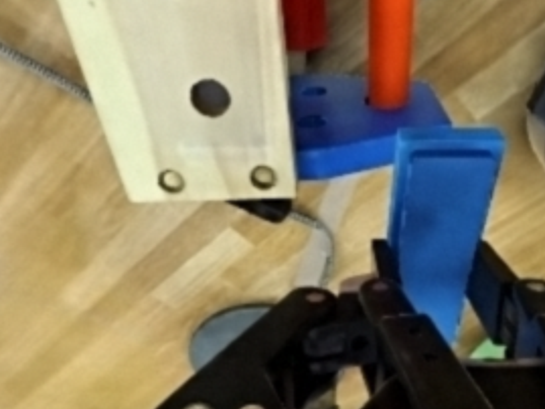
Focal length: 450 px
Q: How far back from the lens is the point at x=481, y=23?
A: 248 millimeters
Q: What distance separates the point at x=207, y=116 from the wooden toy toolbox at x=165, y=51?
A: 25 millimeters
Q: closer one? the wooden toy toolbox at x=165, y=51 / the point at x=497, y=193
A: the wooden toy toolbox at x=165, y=51
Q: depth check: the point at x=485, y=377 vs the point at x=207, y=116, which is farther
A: the point at x=207, y=116
